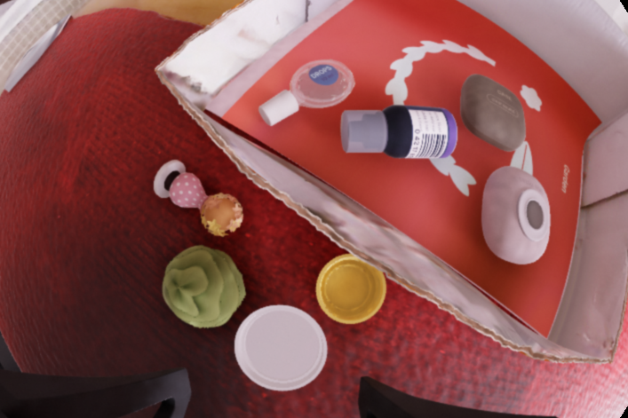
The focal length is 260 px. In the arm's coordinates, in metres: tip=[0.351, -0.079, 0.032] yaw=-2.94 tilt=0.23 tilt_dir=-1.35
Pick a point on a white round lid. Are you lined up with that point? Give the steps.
White round lid: pixel (265, 366)
Spot straight below the gripper: (278, 367)
Gap right in the picture ≈ -0.007 m
Gap up in the picture ≈ 0.000 m
Picture right, in the arm's axes = (cos(yaw), sin(yaw)) = (cos(-2.94), sin(-2.94)) = (-0.980, -0.200)
Picture up, in the arm's axes = (-sin(yaw), cos(yaw)) = (0.200, -0.980)
Move = gap right × picture right + gap up × picture up = -0.007 × (-0.980, -0.200) + 0.000 × (0.200, -0.980) = (0.007, 0.001) m
New position = tip + move = (0.351, -0.079) + (0.007, 0.001) = (0.358, -0.078) m
Length of the move = √(0.007² + 0.001²) = 0.007 m
Lined up (within 0.02 m)? 0.007 < 0.02, so yes
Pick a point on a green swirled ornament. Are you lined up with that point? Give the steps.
Green swirled ornament: pixel (215, 288)
Spot straight below the gripper: (278, 367)
Gap right in the picture ≈ -0.023 m
Gap up in the picture ≈ 0.040 m
Picture right, in the arm's axes = (cos(yaw), sin(yaw)) = (cos(-2.94), sin(-2.94)) = (-0.980, -0.200)
Picture up, in the arm's axes = (-sin(yaw), cos(yaw)) = (0.200, -0.980)
Move = gap right × picture right + gap up × picture up = -0.023 × (-0.980, -0.200) + 0.040 × (0.200, -0.980) = (0.031, -0.035) m
New position = tip + move = (0.351, -0.079) + (0.031, -0.035) = (0.382, -0.114) m
Length of the move = √(0.031² + (-0.035)²) = 0.047 m
Lined up (within 0.02 m)? 0.047 ≥ 0.02, so no
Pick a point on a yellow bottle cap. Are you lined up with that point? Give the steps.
Yellow bottle cap: pixel (354, 303)
Spot straight below the gripper: (278, 367)
Gap right in the picture ≈ 0.036 m
Gap up in the picture ≈ 0.033 m
Picture right, in the arm's axes = (cos(yaw), sin(yaw)) = (cos(-2.94), sin(-2.94)) = (-0.980, -0.200)
Picture up, in the arm's axes = (-sin(yaw), cos(yaw)) = (0.200, -0.980)
Move = gap right × picture right + gap up × picture up = 0.036 × (-0.980, -0.200) + 0.033 × (0.200, -0.980) = (-0.029, -0.040) m
New position = tip + move = (0.351, -0.079) + (-0.029, -0.040) = (0.322, -0.119) m
Length of the move = √((-0.029)² + (-0.040)²) = 0.049 m
Lined up (within 0.02 m)? 0.049 ≥ 0.02, so no
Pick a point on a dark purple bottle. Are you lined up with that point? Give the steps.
Dark purple bottle: pixel (427, 129)
Spot straight below the gripper: (278, 367)
Gap right in the picture ≈ 0.071 m
Gap up in the picture ≈ 0.112 m
Picture right, in the arm's axes = (cos(yaw), sin(yaw)) = (cos(-2.94), sin(-2.94)) = (-0.980, -0.200)
Picture up, in the arm's axes = (-sin(yaw), cos(yaw)) = (0.200, -0.980)
Move = gap right × picture right + gap up × picture up = 0.071 × (-0.980, -0.200) + 0.112 × (0.200, -0.980) = (-0.047, -0.124) m
New position = tip + move = (0.351, -0.079) + (-0.047, -0.124) = (0.304, -0.203) m
Length of the move = √((-0.047)² + (-0.124)²) = 0.133 m
Lined up (within 0.02 m)? 0.133 ≥ 0.02, so no
